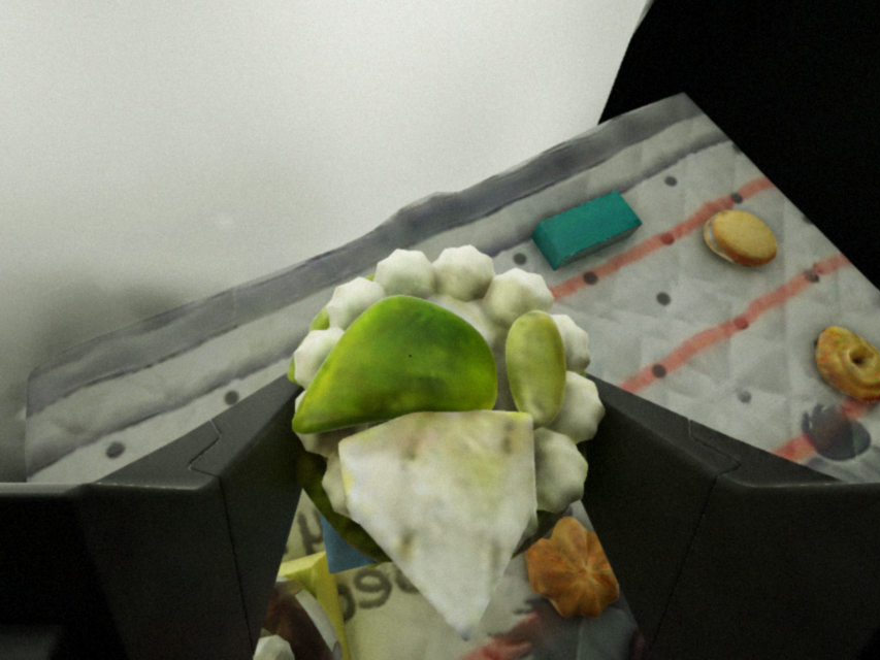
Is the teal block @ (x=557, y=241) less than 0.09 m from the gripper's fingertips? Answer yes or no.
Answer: No.
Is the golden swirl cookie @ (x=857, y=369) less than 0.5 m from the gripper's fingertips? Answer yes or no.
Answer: Yes.
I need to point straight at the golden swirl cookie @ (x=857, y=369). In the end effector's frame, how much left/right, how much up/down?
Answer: 0.256 m right and 0.065 m down.
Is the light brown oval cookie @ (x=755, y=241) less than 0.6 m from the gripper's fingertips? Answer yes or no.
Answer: Yes.
